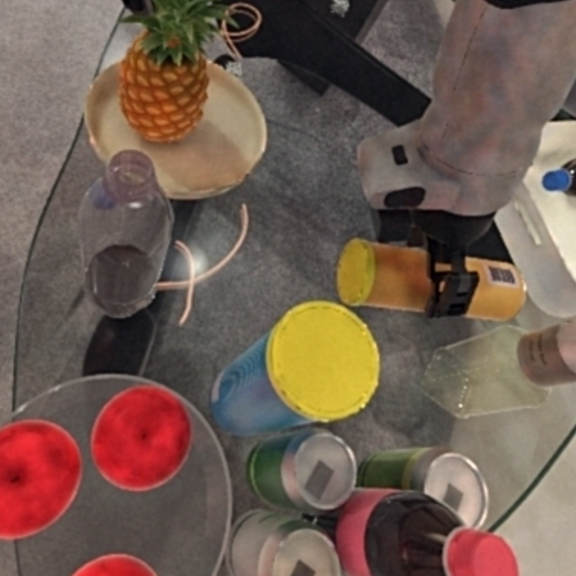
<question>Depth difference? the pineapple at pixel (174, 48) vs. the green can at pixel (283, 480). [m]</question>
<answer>0.056 m</answer>
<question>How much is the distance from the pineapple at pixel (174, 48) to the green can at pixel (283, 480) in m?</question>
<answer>0.368 m</answer>
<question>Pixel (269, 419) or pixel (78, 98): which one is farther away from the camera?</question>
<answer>Pixel (78, 98)</answer>
